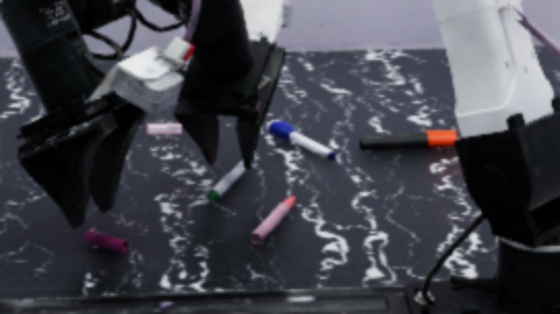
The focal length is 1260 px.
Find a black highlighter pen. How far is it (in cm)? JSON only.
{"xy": [391, 143], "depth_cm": 136.2}
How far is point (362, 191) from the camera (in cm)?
126.0
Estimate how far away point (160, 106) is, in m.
1.031
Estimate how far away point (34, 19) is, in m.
1.064
